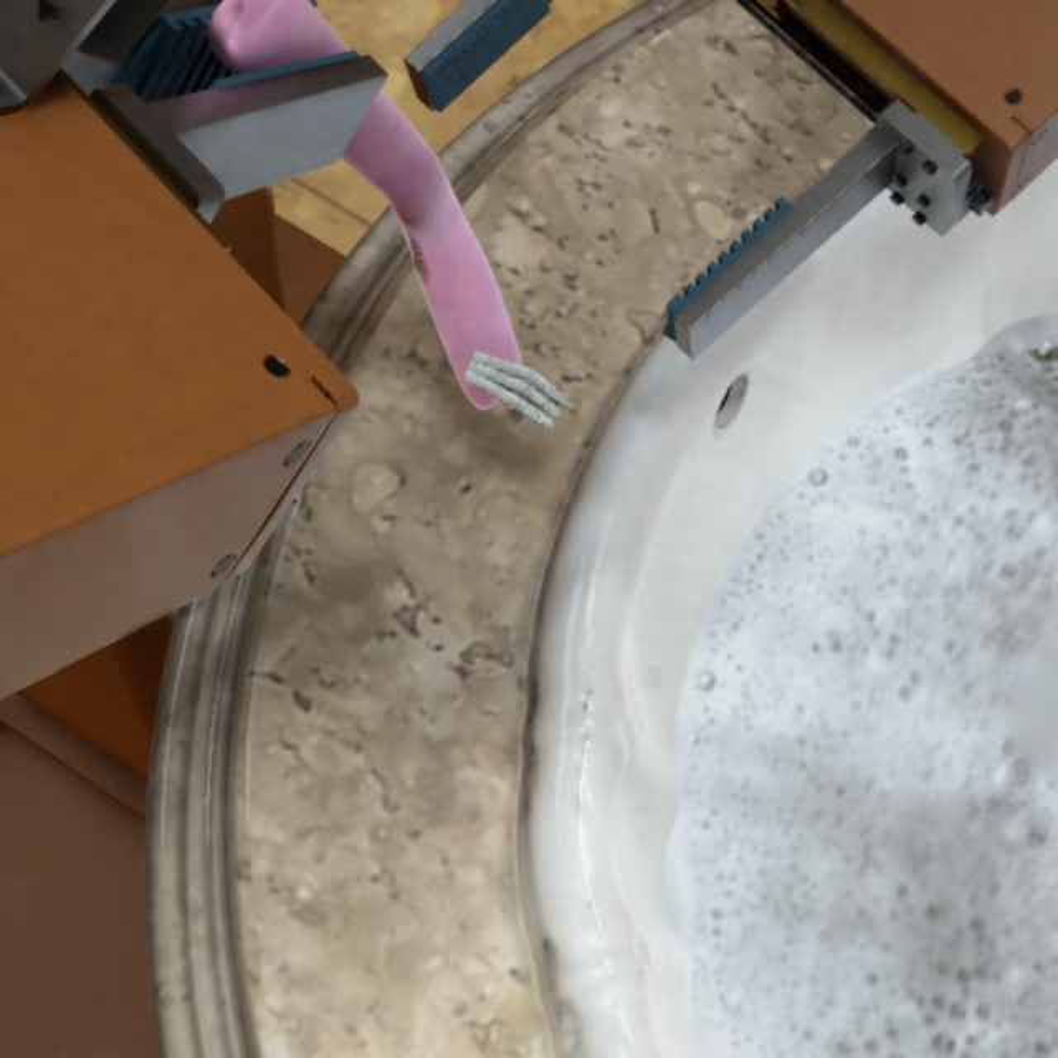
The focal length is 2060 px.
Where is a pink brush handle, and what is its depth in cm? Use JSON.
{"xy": [420, 177], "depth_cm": 46.5}
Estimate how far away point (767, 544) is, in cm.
75.7
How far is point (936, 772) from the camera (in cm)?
72.5
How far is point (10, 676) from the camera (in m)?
0.285
